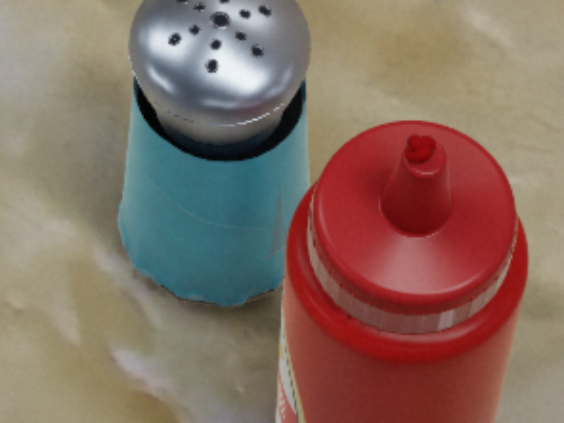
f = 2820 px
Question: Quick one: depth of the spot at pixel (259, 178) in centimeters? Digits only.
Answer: 60.8

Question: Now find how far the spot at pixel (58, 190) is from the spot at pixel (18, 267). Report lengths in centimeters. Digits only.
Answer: 2.2

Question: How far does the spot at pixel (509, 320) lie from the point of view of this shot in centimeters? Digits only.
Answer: 53.5

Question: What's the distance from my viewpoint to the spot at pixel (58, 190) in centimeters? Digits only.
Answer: 66.9

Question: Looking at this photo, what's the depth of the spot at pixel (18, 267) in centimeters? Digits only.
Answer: 65.9

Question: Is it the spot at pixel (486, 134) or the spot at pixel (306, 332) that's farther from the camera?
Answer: spot at pixel (486, 134)

